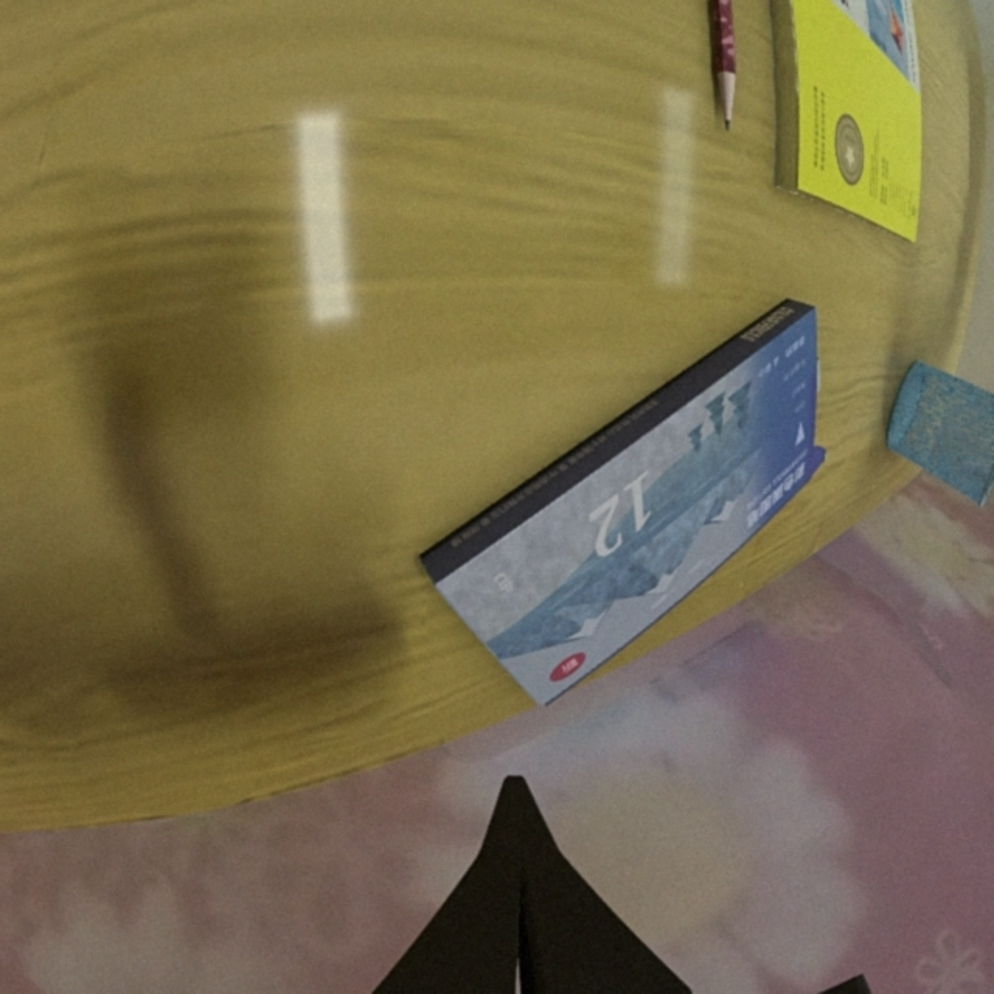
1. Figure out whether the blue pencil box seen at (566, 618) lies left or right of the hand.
right
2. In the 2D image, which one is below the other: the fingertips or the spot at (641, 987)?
the spot at (641, 987)
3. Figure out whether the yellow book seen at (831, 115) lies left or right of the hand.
right
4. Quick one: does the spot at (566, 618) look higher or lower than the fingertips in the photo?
higher
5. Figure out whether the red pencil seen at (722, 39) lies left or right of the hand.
right
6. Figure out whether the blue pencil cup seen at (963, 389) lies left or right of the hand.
right
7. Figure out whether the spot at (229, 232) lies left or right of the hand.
left
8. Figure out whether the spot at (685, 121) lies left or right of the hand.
right
